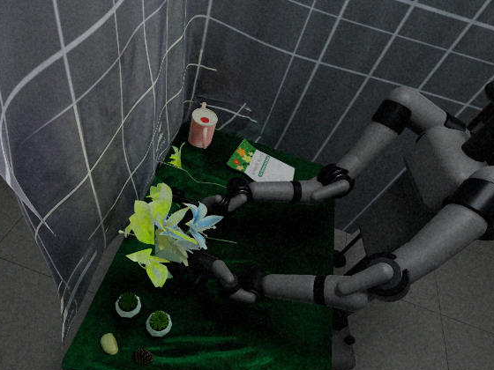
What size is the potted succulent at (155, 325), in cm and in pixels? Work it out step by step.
Actual size ≈ 6.2 cm
Edges: (149, 332), (167, 314)
Size in the image = √((167 - 149)² + (332 - 314)²) = 25 px
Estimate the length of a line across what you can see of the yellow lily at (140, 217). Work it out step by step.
Actual size ≈ 8.8 cm
Edges: (137, 200), (145, 243)
Size in the image = √((145 - 137)² + (243 - 200)²) = 44 px
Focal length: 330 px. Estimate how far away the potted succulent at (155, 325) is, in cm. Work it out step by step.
Depth = focal length × actual size / size in the image = 330 × 6.2 / 25 = 81.8 cm
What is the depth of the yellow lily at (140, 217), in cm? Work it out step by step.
Depth = focal length × actual size / size in the image = 330 × 8.8 / 44 = 66.0 cm
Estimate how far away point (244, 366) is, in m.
0.854
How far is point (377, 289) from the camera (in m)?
0.643
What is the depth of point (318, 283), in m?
0.703
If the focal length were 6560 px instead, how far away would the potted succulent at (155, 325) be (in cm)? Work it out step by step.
Depth = focal length × actual size / size in the image = 6560 × 6.2 / 25 = 1626.9 cm
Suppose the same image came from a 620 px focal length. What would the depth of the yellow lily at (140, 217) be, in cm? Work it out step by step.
Depth = focal length × actual size / size in the image = 620 × 8.8 / 44 = 124.0 cm
